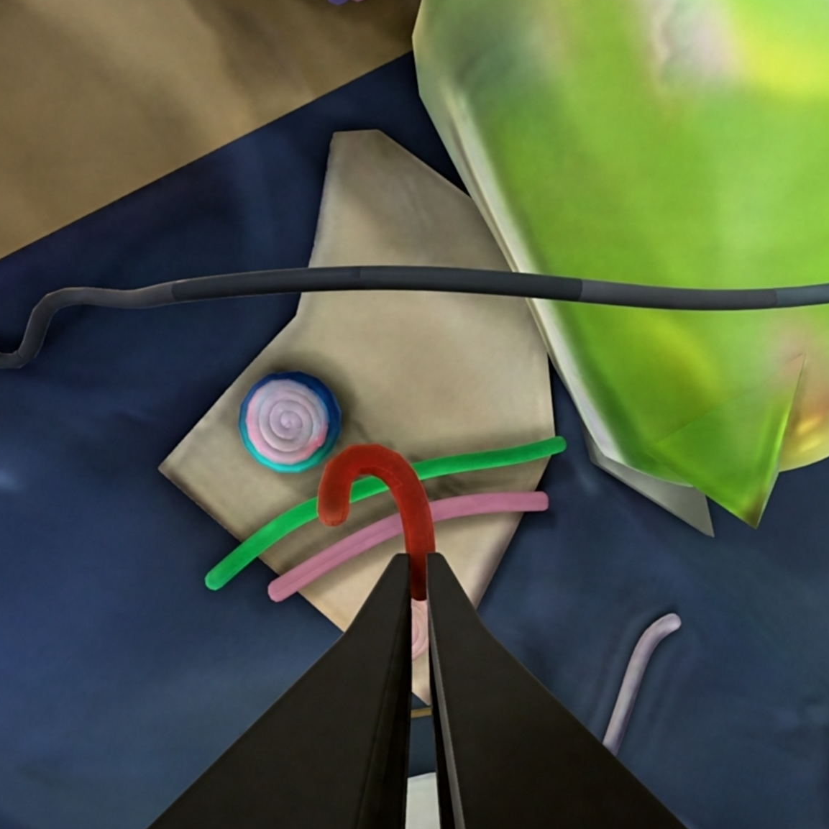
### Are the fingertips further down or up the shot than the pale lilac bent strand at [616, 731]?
The fingertips are further up in the shot.

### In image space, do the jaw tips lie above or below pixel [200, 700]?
In the camera image, the jaw tips are above pixel [200, 700].

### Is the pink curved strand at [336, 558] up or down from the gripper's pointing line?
Shift down.

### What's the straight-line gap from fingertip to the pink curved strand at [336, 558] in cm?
Around 5.7 cm, I'd say.

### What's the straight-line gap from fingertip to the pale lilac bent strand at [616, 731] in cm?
Around 14.1 cm, I'd say.

